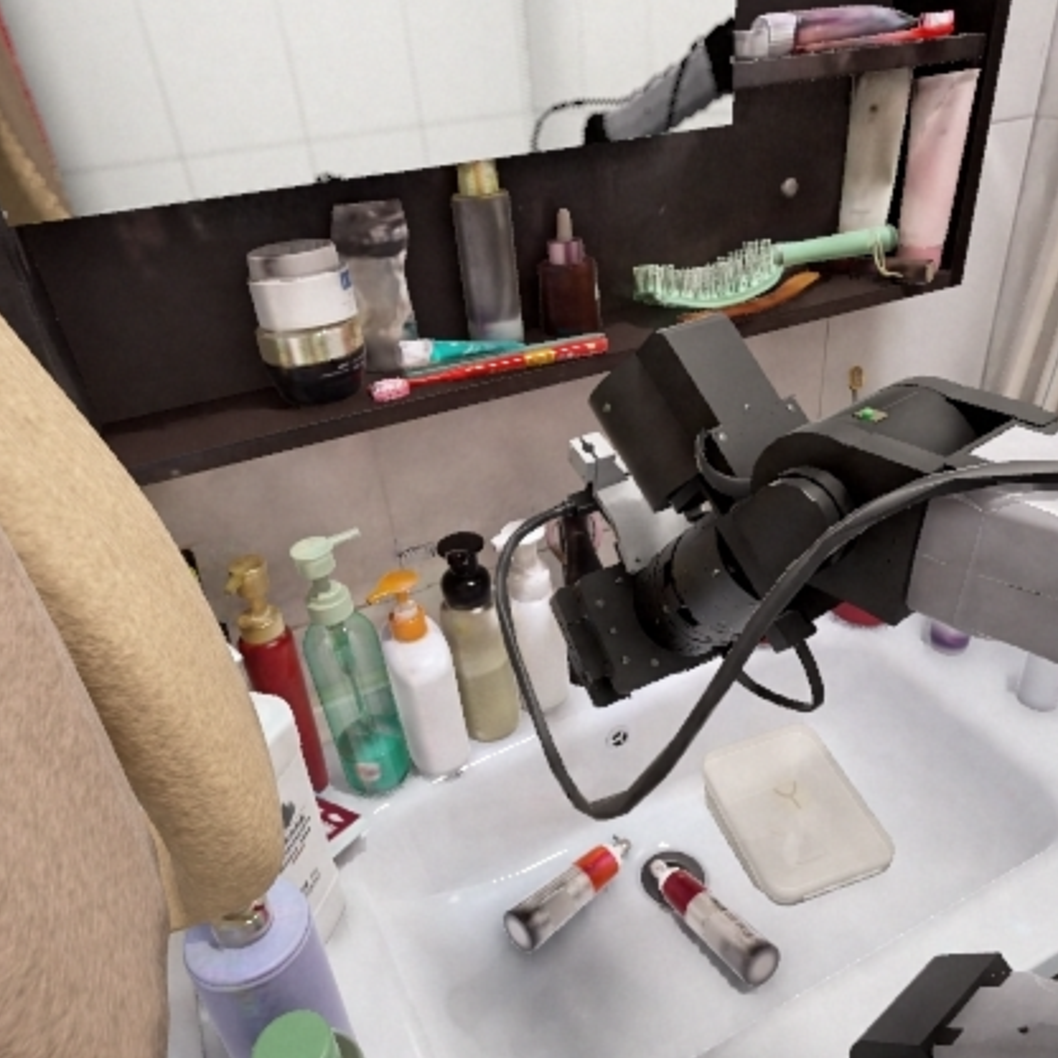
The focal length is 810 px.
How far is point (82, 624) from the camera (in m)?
0.26
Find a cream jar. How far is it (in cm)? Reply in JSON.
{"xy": [326, 293], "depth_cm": 55.5}
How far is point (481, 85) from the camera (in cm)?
50.9
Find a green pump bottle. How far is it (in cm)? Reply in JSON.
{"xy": [362, 741], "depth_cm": 69.6}
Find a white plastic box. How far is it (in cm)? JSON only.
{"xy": [797, 789], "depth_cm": 79.5}
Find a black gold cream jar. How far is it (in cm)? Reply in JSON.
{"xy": [293, 385], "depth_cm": 57.5}
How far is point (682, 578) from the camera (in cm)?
36.4
